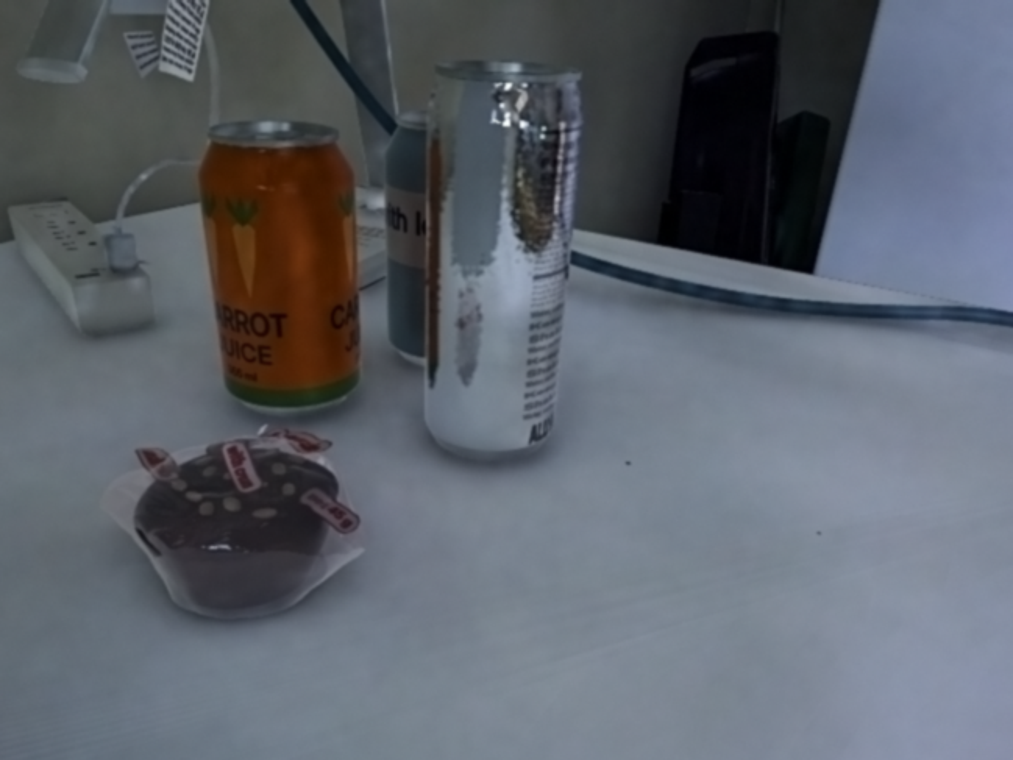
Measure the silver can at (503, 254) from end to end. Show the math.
True size ≈ 16.0 cm
Opposite edges: (502, 460), (505, 61)
Size in the image = √((505 - 502)² + (460 - 61)²) = 399 px
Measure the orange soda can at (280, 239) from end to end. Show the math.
True size ≈ 13.2 cm
Opposite edges: (270, 120), (297, 415)
Size in the image = √((297 - 270)² + (415 - 120)²) = 296 px
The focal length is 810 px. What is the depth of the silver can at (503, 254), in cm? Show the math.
Depth = focal length × true size / size in the image = 810 × 16.0 / 399 = 32.5 cm
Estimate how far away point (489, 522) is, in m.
0.309
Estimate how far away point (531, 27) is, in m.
1.131
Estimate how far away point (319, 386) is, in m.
0.368
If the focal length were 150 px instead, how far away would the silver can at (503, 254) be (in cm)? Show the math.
Depth = focal length × true size / size in the image = 150 × 16.0 / 399 = 6.0 cm
